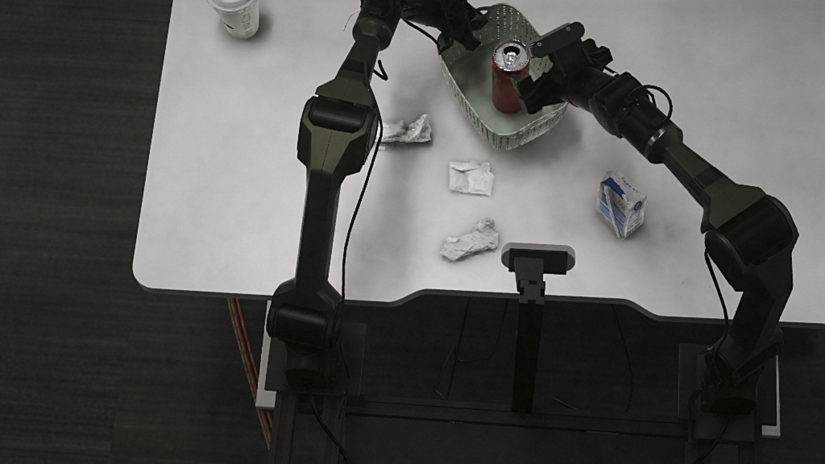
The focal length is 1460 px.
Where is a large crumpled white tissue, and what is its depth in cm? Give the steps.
Pixel: (484, 240)
Edges: (440, 248), (497, 230)
Size in pixels = √((497 − 440)² + (248 − 230)²) = 60 px
True size ≈ 9.2 cm
Depth = focal length × true size ÷ size in pixels = 1460 × 9.2 ÷ 60 = 223.9 cm
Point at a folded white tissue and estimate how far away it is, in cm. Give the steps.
Pixel: (466, 180)
Edges: (449, 173), (493, 179)
Size in pixels = √((493 − 449)² + (179 − 173)²) = 44 px
True size ≈ 7.0 cm
Depth = focal length × true size ÷ size in pixels = 1460 × 7.0 ÷ 44 = 232.3 cm
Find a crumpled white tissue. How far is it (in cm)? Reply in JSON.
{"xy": [415, 134], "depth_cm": 230.5}
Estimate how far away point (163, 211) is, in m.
2.307
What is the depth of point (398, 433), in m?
2.158
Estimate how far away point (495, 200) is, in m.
2.289
